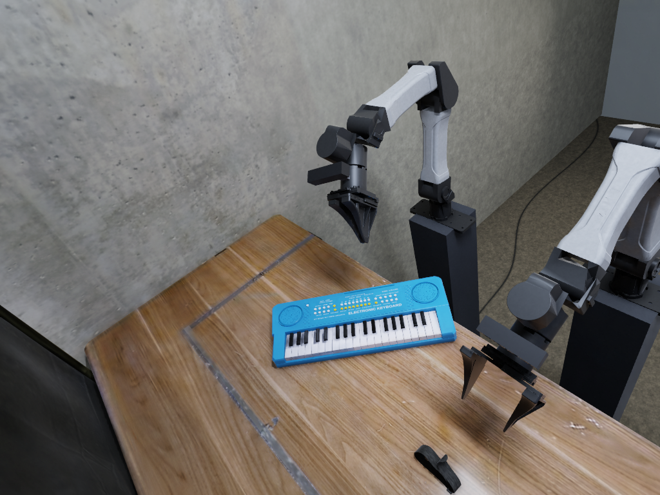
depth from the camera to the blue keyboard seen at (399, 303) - 96 centimeters
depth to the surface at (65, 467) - 71 centimeters
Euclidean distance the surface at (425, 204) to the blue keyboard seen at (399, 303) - 44 centimeters
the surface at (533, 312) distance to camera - 56 centimeters
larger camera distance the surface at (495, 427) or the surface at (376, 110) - the surface at (376, 110)
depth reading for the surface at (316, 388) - 90 centimeters
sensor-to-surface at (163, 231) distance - 123 centimeters
